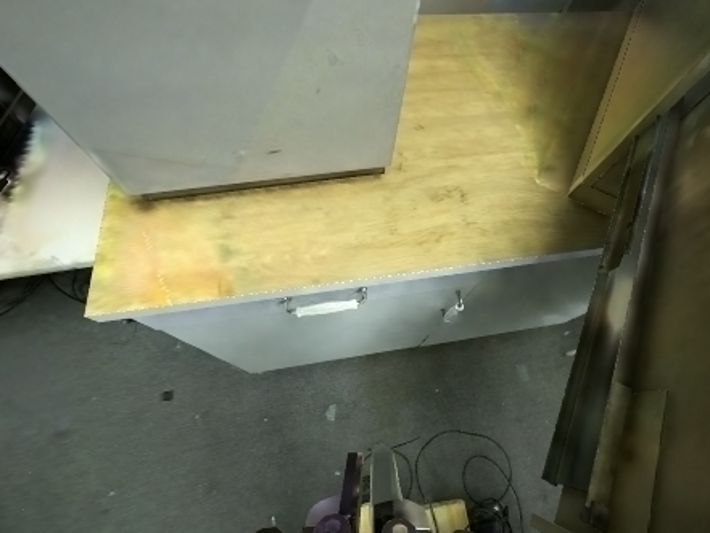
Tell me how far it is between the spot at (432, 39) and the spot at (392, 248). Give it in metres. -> Just about 0.543 m.
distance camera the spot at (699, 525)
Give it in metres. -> 0.157 m from the camera.
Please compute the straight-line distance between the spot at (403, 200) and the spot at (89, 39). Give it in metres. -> 0.403 m
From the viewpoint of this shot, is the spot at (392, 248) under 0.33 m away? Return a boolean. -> False
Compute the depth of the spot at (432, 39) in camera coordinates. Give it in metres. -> Close to 0.734 m.
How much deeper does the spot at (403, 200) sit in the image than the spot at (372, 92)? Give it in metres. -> Around 0.153 m deeper.
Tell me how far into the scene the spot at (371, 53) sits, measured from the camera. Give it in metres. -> Maybe 0.352 m.
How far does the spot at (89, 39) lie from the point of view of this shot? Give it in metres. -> It's about 0.304 m away.
